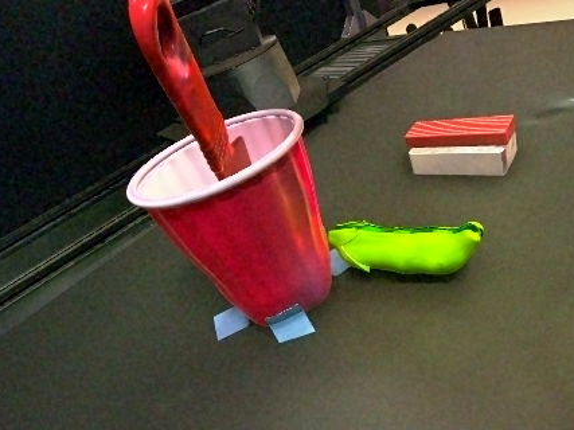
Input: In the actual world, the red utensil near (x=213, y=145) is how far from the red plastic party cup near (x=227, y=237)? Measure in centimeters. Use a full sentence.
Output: The distance separating the red utensil near (x=213, y=145) and the red plastic party cup near (x=227, y=237) is roughly 5.2 cm.
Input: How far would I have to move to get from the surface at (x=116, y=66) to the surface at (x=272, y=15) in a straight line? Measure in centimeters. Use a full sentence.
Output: The segment joining the surface at (x=116, y=66) and the surface at (x=272, y=15) has a length of 27.7 cm.
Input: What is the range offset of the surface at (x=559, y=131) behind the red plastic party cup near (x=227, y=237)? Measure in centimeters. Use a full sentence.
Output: Behind the red plastic party cup near (x=227, y=237), at a greater camera distance, sits the surface at (x=559, y=131), by 10.5 cm.
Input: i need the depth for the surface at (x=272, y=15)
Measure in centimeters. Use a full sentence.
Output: Relative to the camera, the surface at (x=272, y=15) sits at a depth of 71.0 cm.
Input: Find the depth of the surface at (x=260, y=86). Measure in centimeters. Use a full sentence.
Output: In camera coordinates, the surface at (x=260, y=86) has a depth of 46.9 cm.
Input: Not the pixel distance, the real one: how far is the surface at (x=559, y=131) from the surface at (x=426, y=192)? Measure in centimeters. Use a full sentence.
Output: The surface at (x=559, y=131) and the surface at (x=426, y=192) are 11.2 cm apart.
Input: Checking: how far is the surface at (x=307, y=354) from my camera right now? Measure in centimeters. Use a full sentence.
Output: The surface at (x=307, y=354) sits 22.7 cm from the camera.
